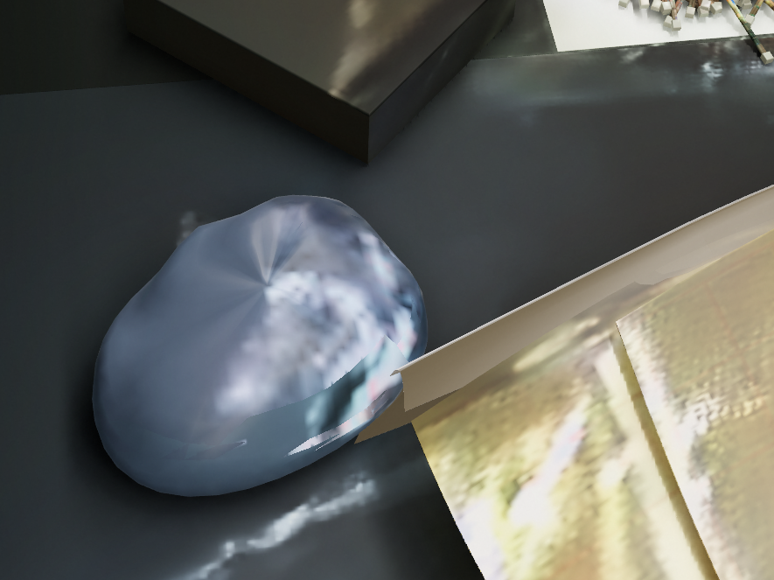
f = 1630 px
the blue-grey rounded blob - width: 126 millimetres
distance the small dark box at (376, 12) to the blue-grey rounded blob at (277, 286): 159 millimetres
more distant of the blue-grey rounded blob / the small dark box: the small dark box
